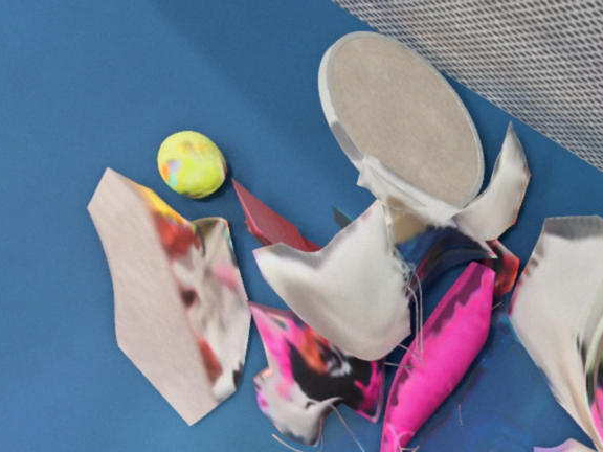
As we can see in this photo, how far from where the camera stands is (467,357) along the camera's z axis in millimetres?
1657

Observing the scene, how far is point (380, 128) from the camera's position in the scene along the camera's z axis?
162.7cm

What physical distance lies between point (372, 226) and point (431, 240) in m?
0.067

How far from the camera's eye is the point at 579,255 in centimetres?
166.7

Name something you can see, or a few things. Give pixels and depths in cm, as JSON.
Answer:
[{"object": "yellow-green ball", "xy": [182, 166], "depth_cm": 170.3}, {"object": "beige cloth", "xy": [156, 285], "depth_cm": 168.4}, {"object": "large pink yarn spool", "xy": [408, 408], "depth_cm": 165.4}]

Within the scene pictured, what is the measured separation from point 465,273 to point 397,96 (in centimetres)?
17.8

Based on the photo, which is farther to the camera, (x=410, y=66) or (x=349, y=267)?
(x=410, y=66)

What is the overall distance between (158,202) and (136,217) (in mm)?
25

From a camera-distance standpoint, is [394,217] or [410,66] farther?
[410,66]

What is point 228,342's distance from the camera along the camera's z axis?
1.693m

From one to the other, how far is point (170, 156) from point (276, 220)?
4.79 inches

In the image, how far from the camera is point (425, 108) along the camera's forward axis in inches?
66.57

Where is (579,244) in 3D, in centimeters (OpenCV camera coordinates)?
(26.1, 1.7, 166.8)

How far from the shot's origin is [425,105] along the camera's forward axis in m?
1.694

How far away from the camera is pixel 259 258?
5.321ft

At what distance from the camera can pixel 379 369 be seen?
65.98 inches

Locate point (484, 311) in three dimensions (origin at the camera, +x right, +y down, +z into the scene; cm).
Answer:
(17.1, 8.0, 165.8)
